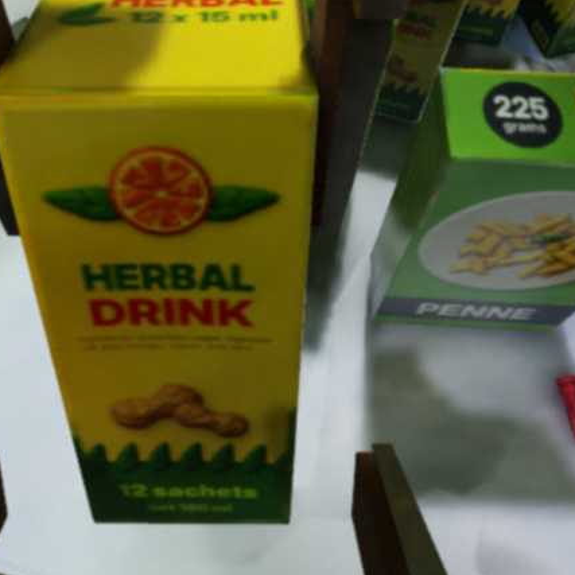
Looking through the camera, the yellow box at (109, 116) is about 3.7 in away.
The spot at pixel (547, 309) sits 13.1 in from the camera.
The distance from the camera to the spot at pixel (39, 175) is 3.9 in.
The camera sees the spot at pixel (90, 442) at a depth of 5.7 in.
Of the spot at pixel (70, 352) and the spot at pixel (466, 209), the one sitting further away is the spot at pixel (466, 209).
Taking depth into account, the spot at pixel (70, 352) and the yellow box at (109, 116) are 2.0 in apart.
